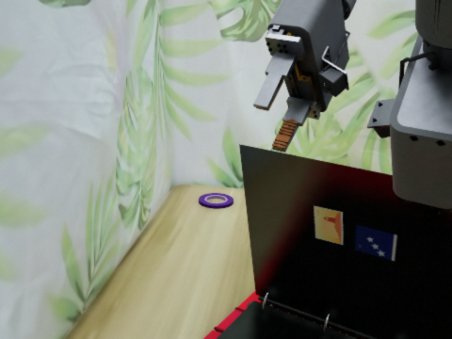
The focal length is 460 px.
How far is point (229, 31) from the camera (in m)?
0.91
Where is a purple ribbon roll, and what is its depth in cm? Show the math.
Pixel: (208, 204)
Opposite edges: (198, 201), (233, 201)
Span in pixels = 233 - 198 = 35 px
True span ≈ 6.8 cm
Depth = focal length · true span / span in pixels = 460 · 6.8 / 35 = 89.4 cm
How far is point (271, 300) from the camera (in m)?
0.58
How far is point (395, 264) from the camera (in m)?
0.45
